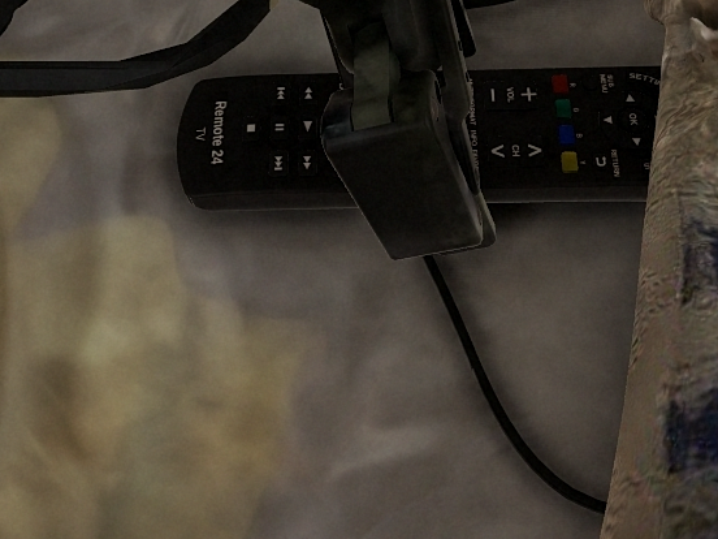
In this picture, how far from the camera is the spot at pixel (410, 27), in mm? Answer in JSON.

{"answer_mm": 216}

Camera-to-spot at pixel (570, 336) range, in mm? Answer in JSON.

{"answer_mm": 293}

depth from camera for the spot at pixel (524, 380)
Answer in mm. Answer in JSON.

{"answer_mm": 286}

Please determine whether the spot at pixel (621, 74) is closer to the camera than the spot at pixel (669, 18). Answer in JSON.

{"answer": false}

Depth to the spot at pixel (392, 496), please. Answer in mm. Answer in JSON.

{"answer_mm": 270}

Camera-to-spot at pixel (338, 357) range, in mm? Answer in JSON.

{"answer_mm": 295}

